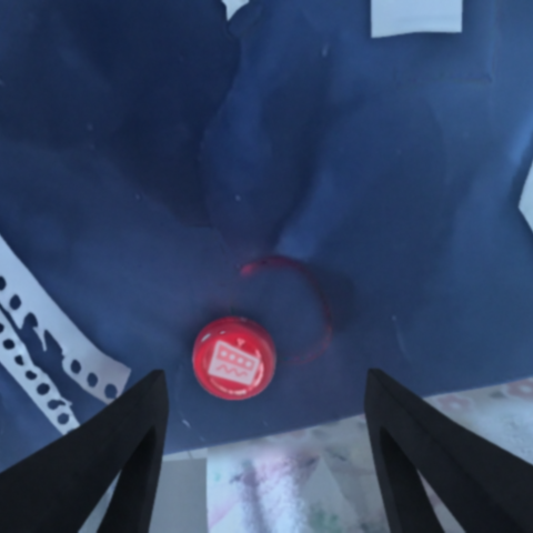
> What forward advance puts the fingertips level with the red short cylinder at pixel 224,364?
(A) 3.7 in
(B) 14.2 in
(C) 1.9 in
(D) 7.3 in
C
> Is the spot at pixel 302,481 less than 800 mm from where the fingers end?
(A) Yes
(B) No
A
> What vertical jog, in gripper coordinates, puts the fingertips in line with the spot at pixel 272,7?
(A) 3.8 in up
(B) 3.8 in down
A
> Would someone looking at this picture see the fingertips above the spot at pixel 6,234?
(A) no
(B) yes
A
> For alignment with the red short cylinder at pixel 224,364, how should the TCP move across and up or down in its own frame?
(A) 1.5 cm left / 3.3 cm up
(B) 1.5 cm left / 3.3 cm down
B
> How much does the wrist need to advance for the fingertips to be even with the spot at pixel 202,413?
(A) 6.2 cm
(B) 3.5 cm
A
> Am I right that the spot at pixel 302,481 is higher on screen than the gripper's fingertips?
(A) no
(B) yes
A
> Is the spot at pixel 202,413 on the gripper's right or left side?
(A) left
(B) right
A
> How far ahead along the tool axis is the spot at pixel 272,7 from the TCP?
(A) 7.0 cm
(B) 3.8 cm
A
